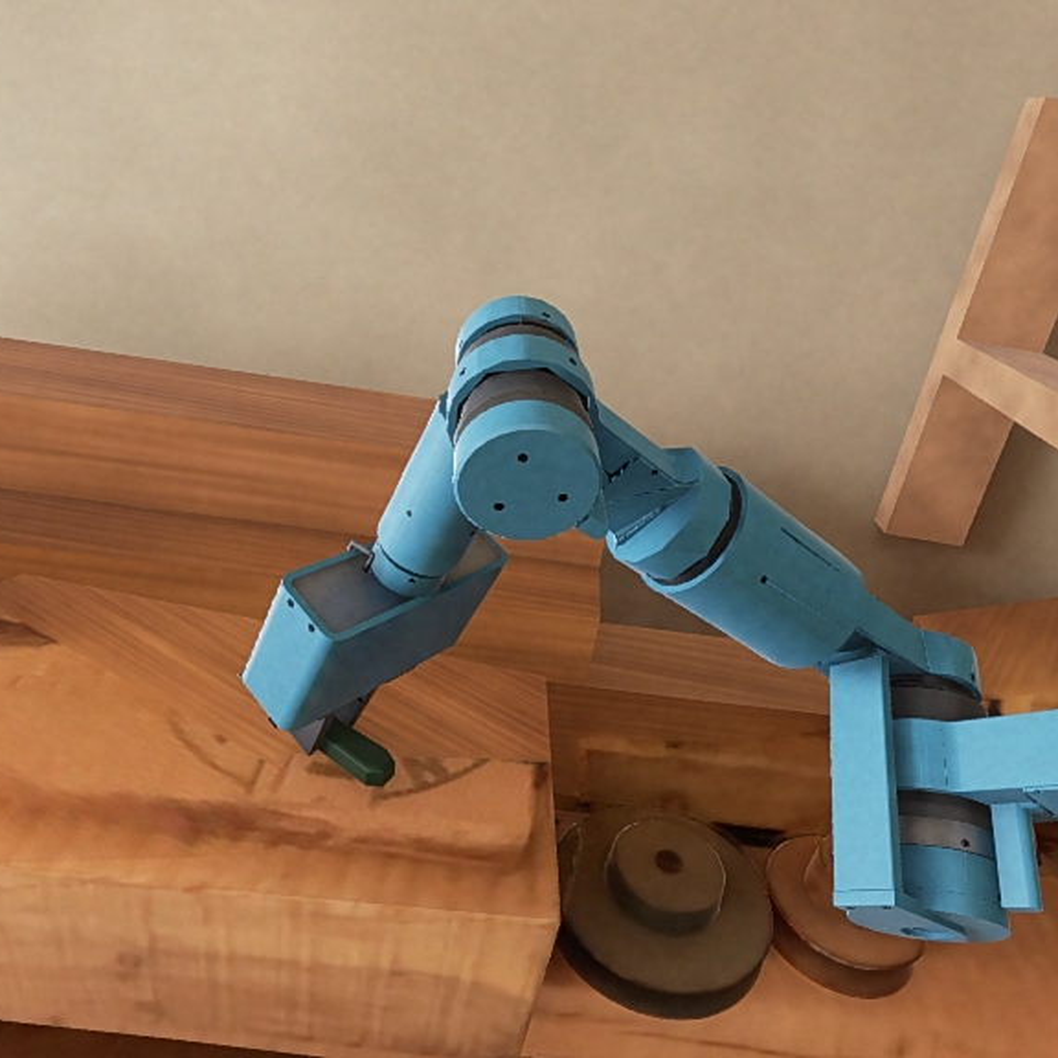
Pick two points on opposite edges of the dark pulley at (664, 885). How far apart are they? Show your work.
Real span: about 16.6 cm
Edge pixels: (662, 1019), (666, 810)
Span in pixels = sqrt((666 - 662)^2 + (1019 - 810)^2) = 209 px
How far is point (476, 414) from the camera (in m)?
0.312
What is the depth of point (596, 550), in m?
0.970
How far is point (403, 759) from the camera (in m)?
0.560
